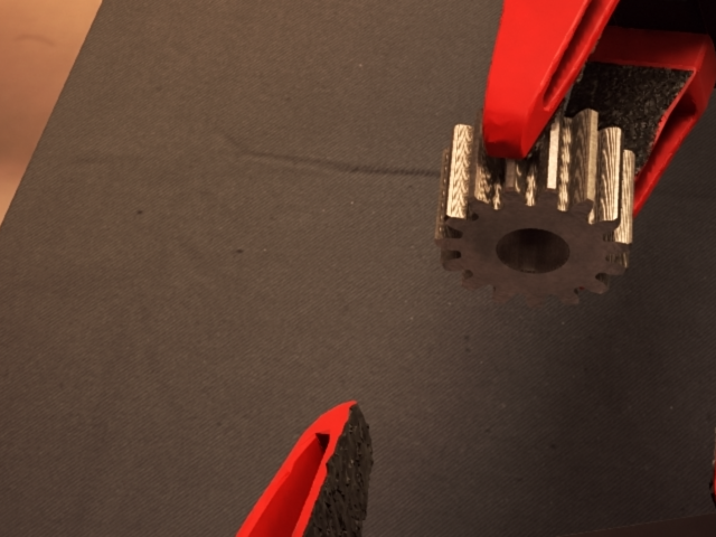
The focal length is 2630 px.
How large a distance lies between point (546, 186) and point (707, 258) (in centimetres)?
28.2

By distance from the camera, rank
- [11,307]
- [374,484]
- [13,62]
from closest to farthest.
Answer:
[374,484] → [11,307] → [13,62]

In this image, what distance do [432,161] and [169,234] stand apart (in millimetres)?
90

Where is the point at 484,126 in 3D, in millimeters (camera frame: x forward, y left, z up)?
(549, -26, 30)

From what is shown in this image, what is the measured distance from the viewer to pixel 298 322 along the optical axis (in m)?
0.81

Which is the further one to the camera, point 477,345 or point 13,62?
point 13,62

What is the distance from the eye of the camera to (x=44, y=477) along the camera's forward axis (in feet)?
2.51

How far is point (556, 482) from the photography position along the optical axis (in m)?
0.75

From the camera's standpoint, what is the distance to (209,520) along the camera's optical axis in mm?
748

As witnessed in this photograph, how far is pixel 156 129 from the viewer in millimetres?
879

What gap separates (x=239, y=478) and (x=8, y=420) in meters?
0.07

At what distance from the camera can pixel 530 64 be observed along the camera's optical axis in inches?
21.68

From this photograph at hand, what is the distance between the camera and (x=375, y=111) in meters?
0.88

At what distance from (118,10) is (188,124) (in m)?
0.07

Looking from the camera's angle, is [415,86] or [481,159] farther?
[415,86]

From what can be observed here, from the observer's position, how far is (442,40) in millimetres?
905

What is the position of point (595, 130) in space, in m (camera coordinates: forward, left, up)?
(0.557, -0.050, 0.029)
